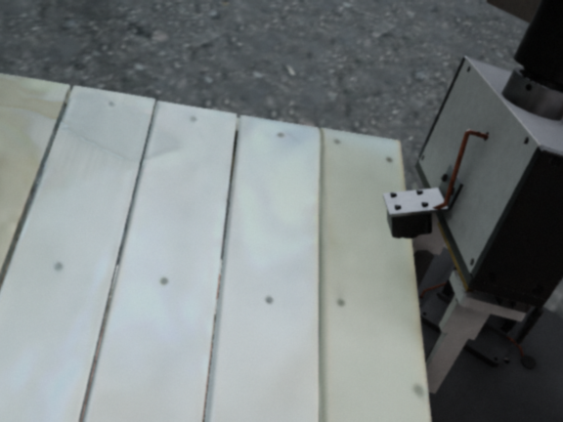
[INFO] spatial distance the point at (118, 330) to the point at (480, 372) (millimetres): 1057
[INFO] point-to-point distance the point at (116, 185)–the point at (236, 245) (millimetres): 88
[INFO] the point at (480, 372) depth (from camera) (millimetres): 1348
[INFO] the point at (236, 245) camera range (millimetres): 474
